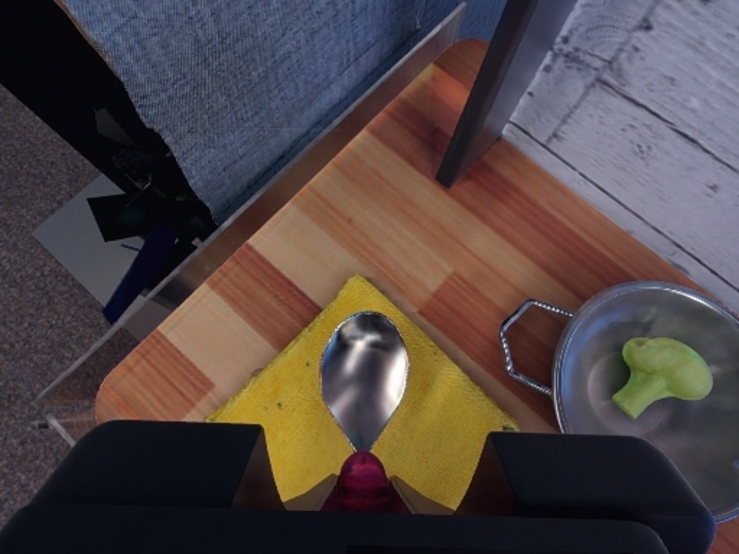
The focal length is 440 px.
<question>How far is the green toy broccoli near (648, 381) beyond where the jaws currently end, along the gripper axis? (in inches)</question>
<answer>Roughly 1.9 in ahead of the tips.</answer>
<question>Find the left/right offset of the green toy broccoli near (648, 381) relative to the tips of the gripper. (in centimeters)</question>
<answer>Roughly 12.6 cm to the right.</answer>
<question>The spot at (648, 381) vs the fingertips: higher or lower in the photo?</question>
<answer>The spot at (648, 381) is higher in the photo.</answer>
